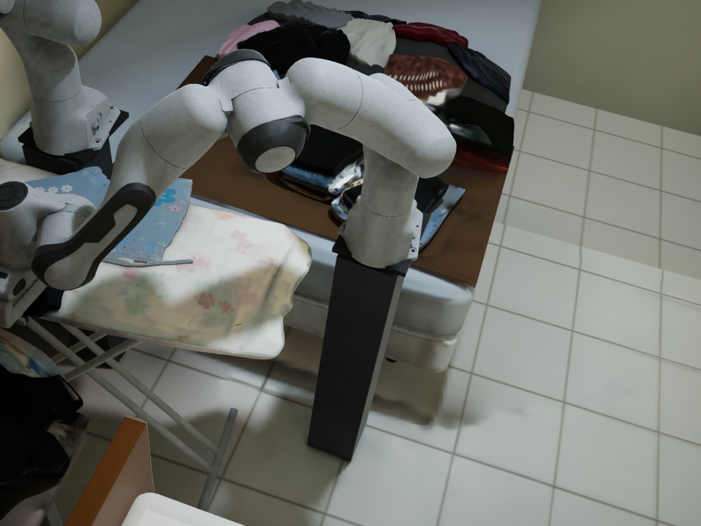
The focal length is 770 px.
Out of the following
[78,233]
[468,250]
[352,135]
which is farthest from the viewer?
[468,250]

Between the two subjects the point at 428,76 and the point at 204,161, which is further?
the point at 428,76

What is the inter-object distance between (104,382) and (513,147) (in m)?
1.385

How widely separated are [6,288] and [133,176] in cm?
33.6

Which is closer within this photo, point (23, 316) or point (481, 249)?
point (23, 316)

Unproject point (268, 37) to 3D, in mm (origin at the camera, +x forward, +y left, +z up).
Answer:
(2436, 260, 715)

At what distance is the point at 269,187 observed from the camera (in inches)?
84.17

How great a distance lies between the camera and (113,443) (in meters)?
0.973

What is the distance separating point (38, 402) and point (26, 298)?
0.220 meters

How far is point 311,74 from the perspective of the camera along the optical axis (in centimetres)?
121.7

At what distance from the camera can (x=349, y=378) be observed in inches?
77.96

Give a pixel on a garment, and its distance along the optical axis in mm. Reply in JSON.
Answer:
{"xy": [322, 13], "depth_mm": 2560}

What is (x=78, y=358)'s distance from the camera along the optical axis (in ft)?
6.161

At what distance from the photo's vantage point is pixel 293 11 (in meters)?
2.591

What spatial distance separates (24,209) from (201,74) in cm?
129.2

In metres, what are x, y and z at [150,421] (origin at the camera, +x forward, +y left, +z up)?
(2.025, 0.528, -0.418)

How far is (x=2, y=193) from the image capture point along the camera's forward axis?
1.271 m

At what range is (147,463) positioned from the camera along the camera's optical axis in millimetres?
1069

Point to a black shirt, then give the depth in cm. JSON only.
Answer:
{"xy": [498, 132], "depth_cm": 232.8}
